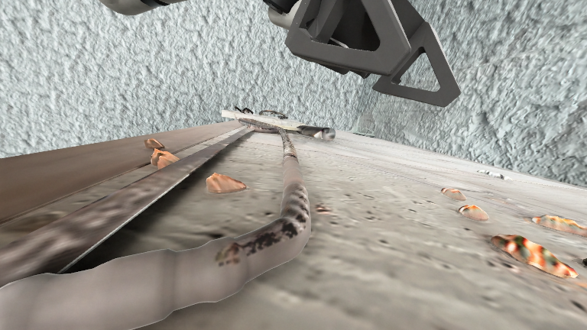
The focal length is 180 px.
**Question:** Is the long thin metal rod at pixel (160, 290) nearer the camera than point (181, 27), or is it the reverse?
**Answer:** long thin metal rod at pixel (160, 290)

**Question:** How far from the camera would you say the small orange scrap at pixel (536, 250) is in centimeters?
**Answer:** 6.4

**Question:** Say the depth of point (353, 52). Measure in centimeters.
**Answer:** 11.0

